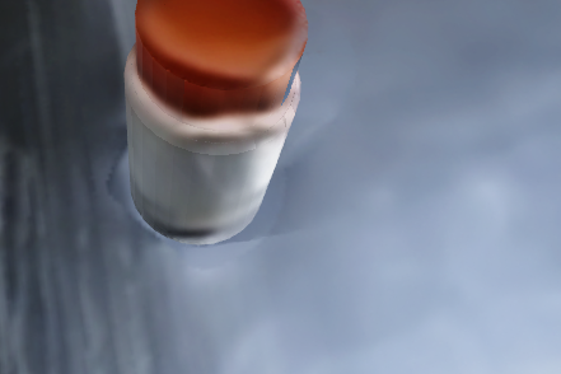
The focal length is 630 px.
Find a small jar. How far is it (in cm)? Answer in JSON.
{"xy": [178, 204], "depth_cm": 17.2}
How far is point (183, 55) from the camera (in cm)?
13.1
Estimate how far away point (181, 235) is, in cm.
19.1
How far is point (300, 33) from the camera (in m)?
0.138
